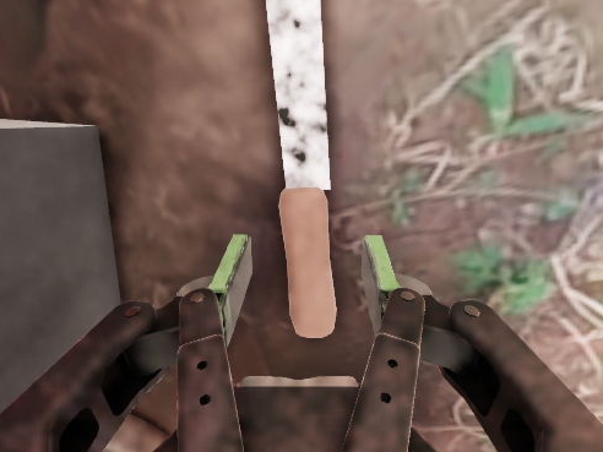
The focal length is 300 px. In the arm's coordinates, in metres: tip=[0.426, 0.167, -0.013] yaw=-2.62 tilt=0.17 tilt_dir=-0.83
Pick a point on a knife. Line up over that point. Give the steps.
Knife: at (310, 172)
Spot straight below the gripper: (307, 244)
Gap right in the image: about 0.002 m
Gap up in the image: about 0.037 m
Image right, in the arm's axes = (cos(yaw), sin(yaw)) = (cos(-2.62), sin(-2.62)) = (-0.867, -0.498)
Image up, in the arm's axes = (-sin(yaw), cos(yaw)) = (0.498, -0.867)
Move = gap right * image right + gap up * image up = 0.002 * (-0.867, -0.498) + 0.037 * (0.498, -0.867) = (0.017, -0.033) m
Target = tip + move = (0.426, 0.167) + (0.017, -0.033) = (0.443, 0.134) m
Length of the move = sqrt(0.017^2 + (-0.033)^2) = 0.037 m
Lined up already (within 0.02 m)? 0.037 >= 0.02, so no
